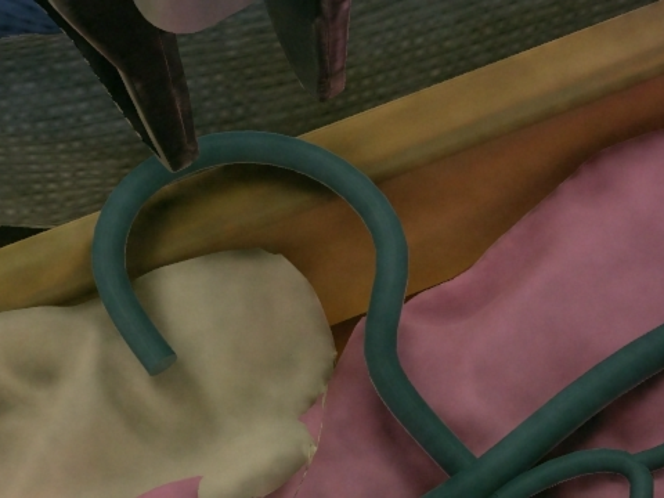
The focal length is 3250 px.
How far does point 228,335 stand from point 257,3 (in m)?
0.08

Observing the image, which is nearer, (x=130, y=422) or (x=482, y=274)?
(x=130, y=422)

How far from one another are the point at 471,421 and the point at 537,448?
0.02 metres

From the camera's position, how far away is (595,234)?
61.9 cm

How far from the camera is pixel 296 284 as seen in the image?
611 millimetres

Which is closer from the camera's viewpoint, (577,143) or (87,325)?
(87,325)

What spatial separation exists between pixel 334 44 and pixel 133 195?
7.1 cm

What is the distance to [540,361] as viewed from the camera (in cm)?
60.2

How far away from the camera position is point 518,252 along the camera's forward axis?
0.63m

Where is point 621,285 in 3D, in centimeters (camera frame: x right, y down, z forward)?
(5.4, 0.7, 61.1)

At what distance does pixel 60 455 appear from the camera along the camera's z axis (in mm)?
568

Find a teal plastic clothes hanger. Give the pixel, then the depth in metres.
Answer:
(578,401), 0.583 metres

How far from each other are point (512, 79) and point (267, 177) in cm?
5.2

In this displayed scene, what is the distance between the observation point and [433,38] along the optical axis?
656 mm

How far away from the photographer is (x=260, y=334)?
1.975 ft

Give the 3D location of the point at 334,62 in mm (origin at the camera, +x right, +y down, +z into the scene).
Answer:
(0, -31, 539)

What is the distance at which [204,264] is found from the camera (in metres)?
0.60
